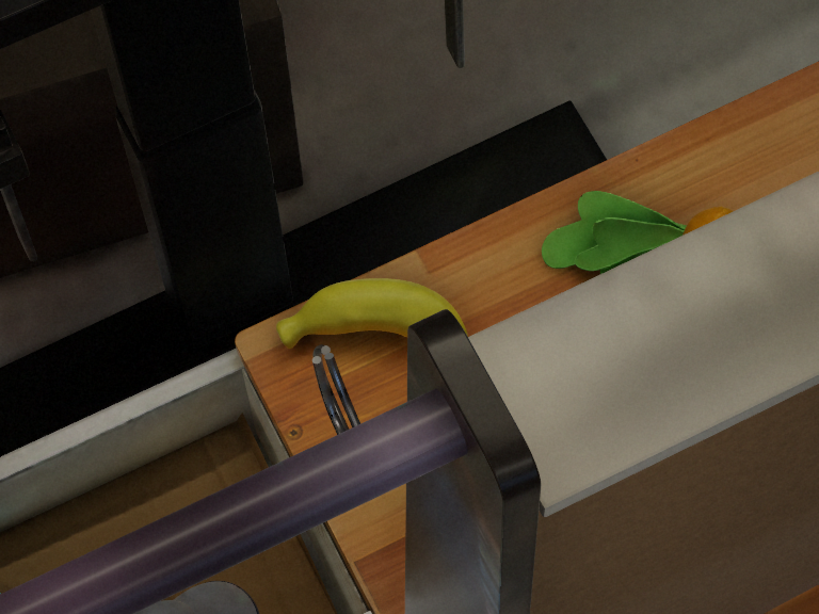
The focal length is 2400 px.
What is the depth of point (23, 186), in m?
1.743
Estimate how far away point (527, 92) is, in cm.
192.4
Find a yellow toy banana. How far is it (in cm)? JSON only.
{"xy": [333, 311], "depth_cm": 120.0}
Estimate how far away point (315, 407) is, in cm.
121.1
